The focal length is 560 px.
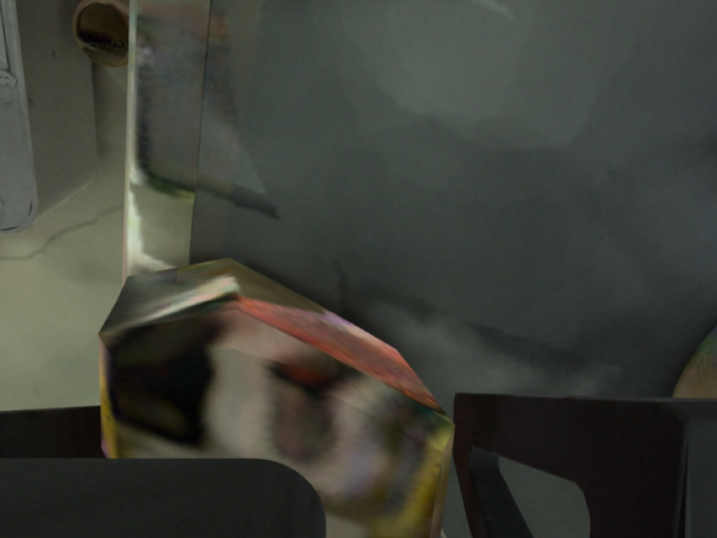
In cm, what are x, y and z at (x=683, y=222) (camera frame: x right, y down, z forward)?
(7.3, -1.1, 13.0)

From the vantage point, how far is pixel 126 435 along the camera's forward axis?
0.093 m

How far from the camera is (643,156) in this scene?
0.405 feet

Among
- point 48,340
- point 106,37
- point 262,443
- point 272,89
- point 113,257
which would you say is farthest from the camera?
point 48,340

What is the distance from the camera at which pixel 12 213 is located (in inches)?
26.34

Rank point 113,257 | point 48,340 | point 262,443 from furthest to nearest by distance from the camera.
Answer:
point 48,340 > point 113,257 > point 262,443

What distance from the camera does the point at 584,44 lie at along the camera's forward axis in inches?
4.47

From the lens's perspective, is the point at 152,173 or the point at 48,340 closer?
the point at 152,173

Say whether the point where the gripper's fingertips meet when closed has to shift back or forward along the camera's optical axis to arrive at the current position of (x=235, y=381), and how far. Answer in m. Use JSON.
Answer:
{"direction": "back", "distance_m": 0.036}

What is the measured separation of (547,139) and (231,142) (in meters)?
0.067

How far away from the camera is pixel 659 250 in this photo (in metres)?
0.133

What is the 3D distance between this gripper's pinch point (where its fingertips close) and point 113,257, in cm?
92.8

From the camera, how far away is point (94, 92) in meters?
0.844

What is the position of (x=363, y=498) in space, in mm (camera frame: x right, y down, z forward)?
(1, 41, 101)

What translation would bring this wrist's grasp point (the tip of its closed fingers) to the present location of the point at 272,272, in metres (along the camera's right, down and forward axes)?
(-0.003, -0.035, 0.007)

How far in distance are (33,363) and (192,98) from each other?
111.1 cm

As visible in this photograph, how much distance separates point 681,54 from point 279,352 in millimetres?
98

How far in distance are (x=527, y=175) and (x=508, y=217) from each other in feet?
0.033

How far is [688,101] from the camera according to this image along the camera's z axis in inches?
4.69

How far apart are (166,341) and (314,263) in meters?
0.049

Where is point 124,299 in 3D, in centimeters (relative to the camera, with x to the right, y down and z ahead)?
(-4.5, 0.6, 10.7)

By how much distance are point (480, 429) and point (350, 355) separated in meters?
0.027

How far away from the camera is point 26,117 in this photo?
62.3 cm

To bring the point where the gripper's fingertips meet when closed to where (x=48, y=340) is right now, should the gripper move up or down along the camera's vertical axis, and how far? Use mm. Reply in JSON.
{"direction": "down", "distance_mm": 97}

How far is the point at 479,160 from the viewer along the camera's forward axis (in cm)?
12.3

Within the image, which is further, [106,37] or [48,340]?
[48,340]
